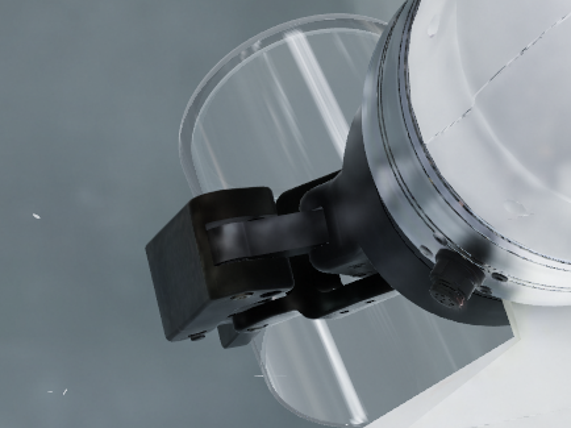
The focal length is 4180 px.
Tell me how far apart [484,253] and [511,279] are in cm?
1.3

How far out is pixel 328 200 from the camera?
3.452 feet

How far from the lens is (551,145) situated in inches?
34.80

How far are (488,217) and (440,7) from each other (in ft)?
0.159

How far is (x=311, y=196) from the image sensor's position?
105.8cm

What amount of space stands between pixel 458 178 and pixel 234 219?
5.00 inches

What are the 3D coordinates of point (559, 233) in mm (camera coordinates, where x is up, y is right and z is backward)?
(-4, 61, -934)

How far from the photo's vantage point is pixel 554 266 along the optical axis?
952 millimetres

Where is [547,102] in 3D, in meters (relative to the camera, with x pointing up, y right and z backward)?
(0.023, 0.055, -0.871)

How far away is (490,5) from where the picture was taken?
88.2cm

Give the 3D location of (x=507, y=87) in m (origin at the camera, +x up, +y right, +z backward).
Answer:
(0.027, 0.047, -0.884)

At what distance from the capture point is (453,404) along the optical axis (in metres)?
0.976

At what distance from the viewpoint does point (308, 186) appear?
1.089m

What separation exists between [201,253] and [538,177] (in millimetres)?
167

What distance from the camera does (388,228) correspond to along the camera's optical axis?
101.2 cm

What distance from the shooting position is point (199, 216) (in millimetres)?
1051
